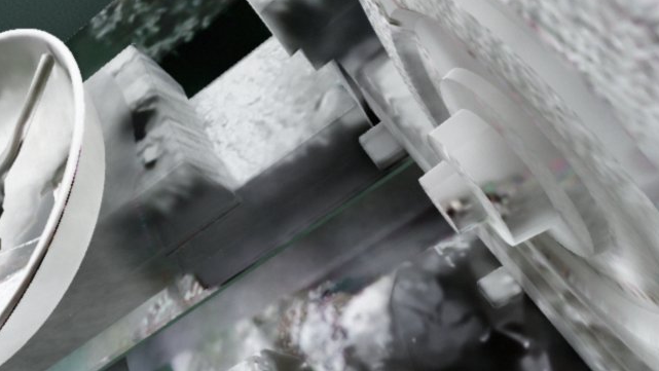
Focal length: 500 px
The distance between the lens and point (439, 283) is 116cm.
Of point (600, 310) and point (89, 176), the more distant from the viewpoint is point (89, 176).
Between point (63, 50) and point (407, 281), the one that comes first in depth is point (63, 50).
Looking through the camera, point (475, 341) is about 109cm away.
